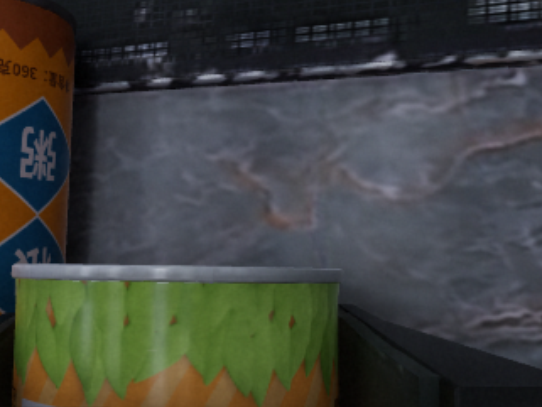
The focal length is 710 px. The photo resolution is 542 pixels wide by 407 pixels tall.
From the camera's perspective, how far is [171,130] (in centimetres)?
21.6

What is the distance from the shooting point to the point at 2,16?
0.177m

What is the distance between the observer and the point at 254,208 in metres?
0.204

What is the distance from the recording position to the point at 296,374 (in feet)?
0.460

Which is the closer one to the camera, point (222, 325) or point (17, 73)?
point (222, 325)

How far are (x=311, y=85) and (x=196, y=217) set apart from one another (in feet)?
0.167

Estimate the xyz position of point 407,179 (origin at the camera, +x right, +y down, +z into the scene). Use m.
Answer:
(0.035, -0.006, 0.188)

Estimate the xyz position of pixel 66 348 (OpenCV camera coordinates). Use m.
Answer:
(-0.039, 0.028, 0.133)

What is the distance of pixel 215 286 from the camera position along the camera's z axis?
0.433 ft

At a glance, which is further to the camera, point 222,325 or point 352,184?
point 352,184

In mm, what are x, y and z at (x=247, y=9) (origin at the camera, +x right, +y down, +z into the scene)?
(-7, -56, 205)

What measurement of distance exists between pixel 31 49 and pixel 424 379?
0.426ft

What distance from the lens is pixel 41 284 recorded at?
0.455 feet

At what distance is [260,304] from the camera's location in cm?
13.6

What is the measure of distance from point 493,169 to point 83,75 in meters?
0.128

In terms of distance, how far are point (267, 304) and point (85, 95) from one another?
0.407 ft

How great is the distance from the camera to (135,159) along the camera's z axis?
0.220m

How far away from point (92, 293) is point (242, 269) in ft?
0.095

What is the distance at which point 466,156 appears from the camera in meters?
0.184

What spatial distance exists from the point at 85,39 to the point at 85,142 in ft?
0.110
